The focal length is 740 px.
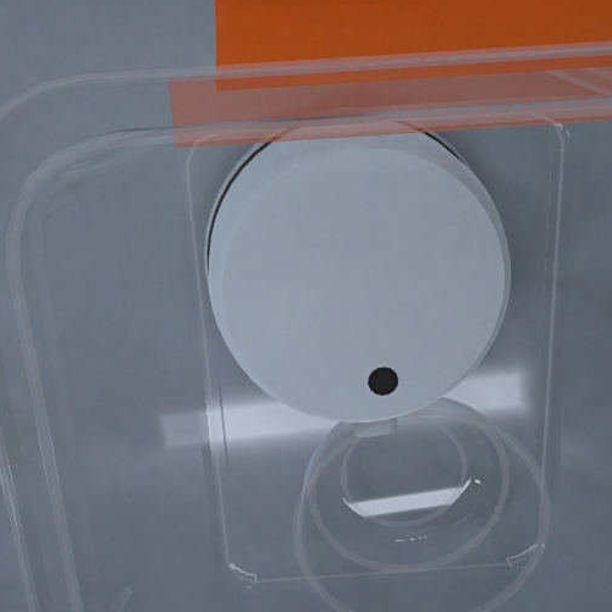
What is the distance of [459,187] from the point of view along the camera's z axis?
198 mm

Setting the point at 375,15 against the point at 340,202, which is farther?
the point at 340,202

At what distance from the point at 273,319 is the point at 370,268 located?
3.1 centimetres

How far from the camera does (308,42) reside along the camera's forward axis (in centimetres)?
11.4

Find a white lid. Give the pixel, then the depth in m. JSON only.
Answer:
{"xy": [320, 282], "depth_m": 0.204}

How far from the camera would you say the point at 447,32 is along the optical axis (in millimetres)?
115

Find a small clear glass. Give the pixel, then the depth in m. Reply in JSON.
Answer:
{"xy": [375, 502], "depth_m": 0.274}

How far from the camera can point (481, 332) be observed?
211mm

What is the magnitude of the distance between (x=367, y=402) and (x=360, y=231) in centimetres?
5.1

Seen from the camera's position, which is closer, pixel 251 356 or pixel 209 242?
pixel 251 356

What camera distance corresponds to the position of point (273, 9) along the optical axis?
0.12 meters

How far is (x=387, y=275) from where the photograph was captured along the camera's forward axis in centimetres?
20.4

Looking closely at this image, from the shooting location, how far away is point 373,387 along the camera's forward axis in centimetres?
21.4

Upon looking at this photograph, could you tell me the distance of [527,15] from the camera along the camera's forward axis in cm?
11.7

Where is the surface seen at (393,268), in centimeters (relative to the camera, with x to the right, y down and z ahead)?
(2.4, -1.0, 20.3)

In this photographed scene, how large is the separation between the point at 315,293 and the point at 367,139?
4.3 cm

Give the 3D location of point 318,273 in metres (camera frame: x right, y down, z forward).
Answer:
(0.003, -0.009, 0.203)

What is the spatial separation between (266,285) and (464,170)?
6.2 centimetres
